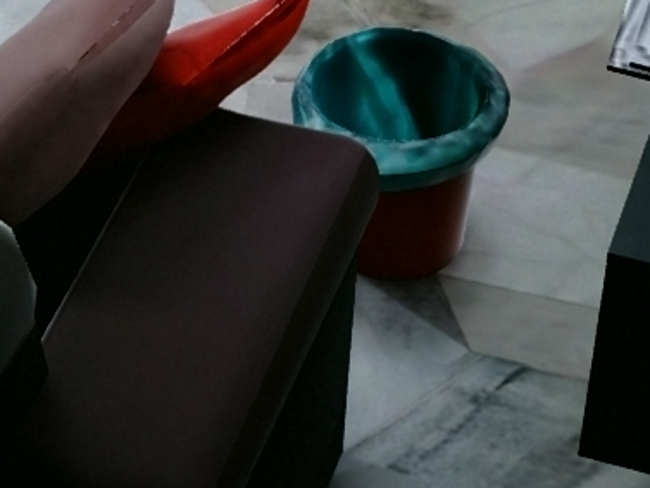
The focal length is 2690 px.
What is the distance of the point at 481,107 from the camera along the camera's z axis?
367.5 centimetres

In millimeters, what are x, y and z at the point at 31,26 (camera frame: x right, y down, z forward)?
(-329, -244, 3019)

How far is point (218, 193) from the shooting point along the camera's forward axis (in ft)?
10.198

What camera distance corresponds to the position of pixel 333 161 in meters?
3.155

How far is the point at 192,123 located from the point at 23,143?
0.279m

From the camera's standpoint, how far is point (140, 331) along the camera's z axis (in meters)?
2.945

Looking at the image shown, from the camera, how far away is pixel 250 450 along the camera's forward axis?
2894 millimetres

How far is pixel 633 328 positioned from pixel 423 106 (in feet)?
2.648

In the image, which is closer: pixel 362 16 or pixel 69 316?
pixel 69 316

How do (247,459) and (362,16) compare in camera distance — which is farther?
(362,16)

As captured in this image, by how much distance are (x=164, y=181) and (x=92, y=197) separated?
0.189 m

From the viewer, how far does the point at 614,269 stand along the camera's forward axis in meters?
3.073

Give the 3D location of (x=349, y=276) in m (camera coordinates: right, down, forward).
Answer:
(0.029, 0.039, 3.255)

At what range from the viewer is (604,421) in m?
3.249

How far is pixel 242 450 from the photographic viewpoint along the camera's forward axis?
2877 millimetres

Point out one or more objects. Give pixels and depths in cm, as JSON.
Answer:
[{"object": "pink cushion", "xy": [57, 93], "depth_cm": 294.7}]

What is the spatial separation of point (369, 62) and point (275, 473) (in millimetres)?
873

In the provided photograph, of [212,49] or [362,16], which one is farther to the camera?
[362,16]
